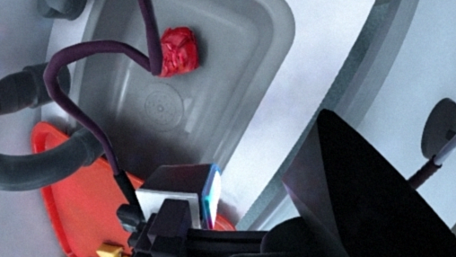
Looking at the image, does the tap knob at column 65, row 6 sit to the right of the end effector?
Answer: No.
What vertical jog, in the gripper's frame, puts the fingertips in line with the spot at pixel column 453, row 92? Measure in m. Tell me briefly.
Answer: Shift 0.049 m up.
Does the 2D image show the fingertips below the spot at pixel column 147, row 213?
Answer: No.
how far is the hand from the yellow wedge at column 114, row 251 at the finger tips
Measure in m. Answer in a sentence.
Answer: The yellow wedge at column 114, row 251 lies roughly 0.289 m from the fingertips.
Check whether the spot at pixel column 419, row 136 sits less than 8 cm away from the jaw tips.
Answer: No.
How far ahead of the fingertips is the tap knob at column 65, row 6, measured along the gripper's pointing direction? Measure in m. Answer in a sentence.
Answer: Along the gripper's pointing direction, the tap knob at column 65, row 6 lies ahead of the fingertips by 0.017 m.
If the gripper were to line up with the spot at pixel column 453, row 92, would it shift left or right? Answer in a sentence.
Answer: To line up with the spot at pixel column 453, row 92, the gripper must shift right.
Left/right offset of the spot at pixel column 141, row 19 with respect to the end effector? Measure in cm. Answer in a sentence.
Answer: The left-right offset of the spot at pixel column 141, row 19 with respect to the end effector is 12.8 cm left.
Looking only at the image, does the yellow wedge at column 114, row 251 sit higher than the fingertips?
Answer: No.
